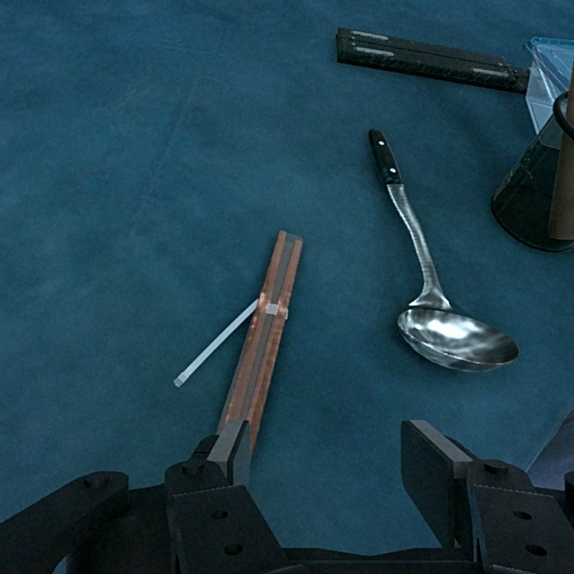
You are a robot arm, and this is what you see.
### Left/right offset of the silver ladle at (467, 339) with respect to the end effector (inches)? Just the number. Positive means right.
4.5

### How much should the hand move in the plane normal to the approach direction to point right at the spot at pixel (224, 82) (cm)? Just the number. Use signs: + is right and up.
-7.8, 27.9

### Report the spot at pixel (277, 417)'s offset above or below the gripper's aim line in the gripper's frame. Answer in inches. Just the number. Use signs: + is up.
-0.8

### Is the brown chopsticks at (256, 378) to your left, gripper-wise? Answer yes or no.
yes

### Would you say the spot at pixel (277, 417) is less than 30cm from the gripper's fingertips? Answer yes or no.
yes

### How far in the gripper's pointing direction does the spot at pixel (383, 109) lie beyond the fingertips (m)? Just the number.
0.303

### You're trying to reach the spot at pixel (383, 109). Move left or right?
right

